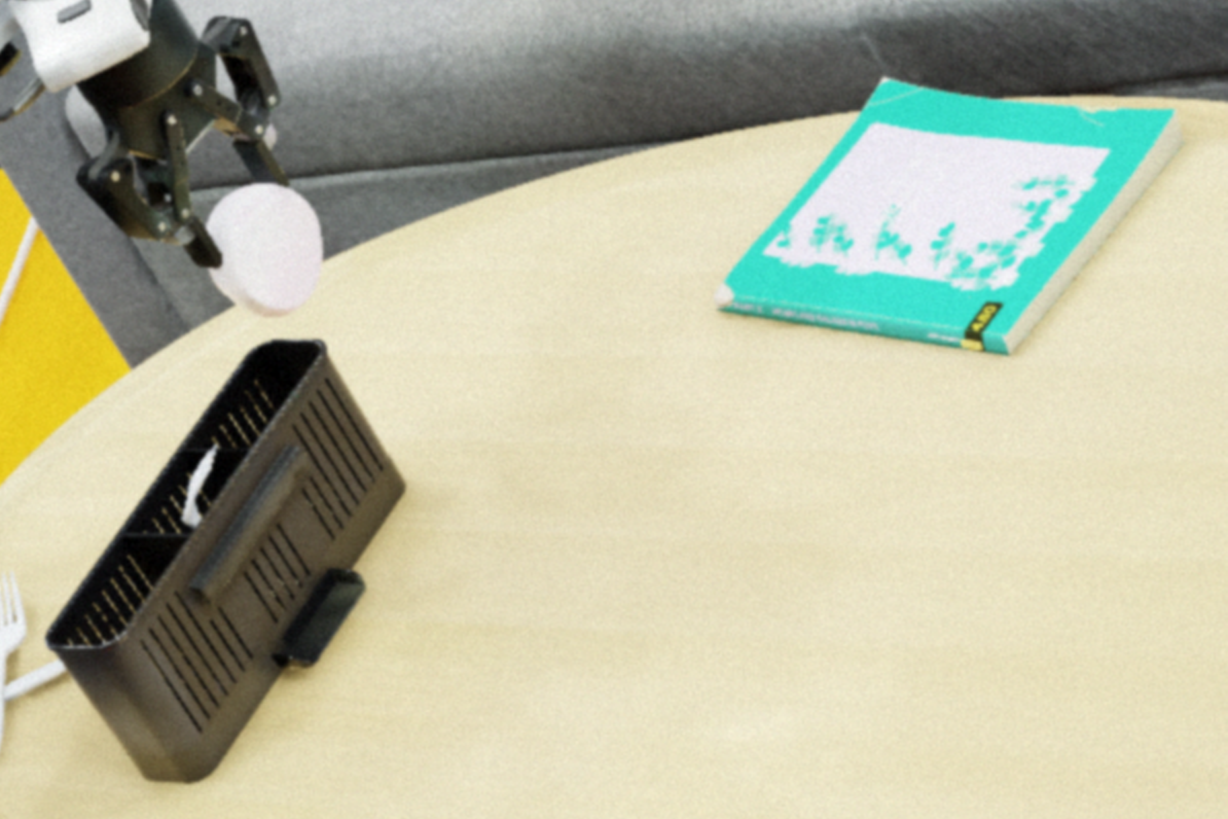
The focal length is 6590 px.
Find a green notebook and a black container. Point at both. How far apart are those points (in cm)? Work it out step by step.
Green notebook: pixel (904, 219), depth ≈ 388.0 cm
Black container: pixel (243, 533), depth ≈ 381.7 cm
Offset in the image plane ≈ 43.1 cm
Depth offset = 388.0 − 381.7 = 6.3 cm
Total distance = √(offset in the image plane² + depth offset²) = √(43.1² + 6.3²) = 43.6 cm
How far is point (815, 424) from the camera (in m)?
3.792
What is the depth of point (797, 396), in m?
3.822
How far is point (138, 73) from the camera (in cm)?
373.0
